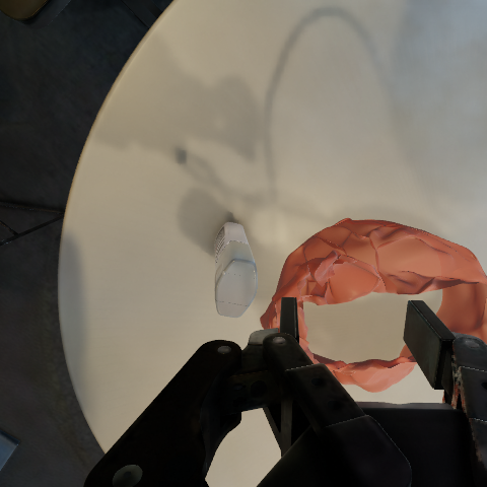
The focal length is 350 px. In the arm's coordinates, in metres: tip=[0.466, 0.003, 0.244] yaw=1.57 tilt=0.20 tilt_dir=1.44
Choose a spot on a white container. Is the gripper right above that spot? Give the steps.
White container: at (235, 233)
Going straight down, the gripper lands at: (276, 219)
Gap right in the image ≈ -0.045 m
Gap up in the image ≈ -0.002 m
Image right, in the arm's axes = (cos(yaw), sin(yaw)) = (cos(1.57), sin(1.57)) = (0.001, 1.000)
Image up, in the arm's axes = (-sin(yaw), cos(yaw)) = (-1.000, 0.001)
Move = gap right · image right + gap up · image up = -0.045 · (0.001, 1.000) + (-0.002) · (-1.000, 0.001) = (0.002, -0.045) m
Goal = tip + move = (0.466, 0.003) + (0.002, -0.045) = (0.468, -0.042) m
Length of the move = √(0.002² + (-0.045)²) = 0.045 m
Lined up (within 0.02 m)? 0.045 ≥ 0.02, so no
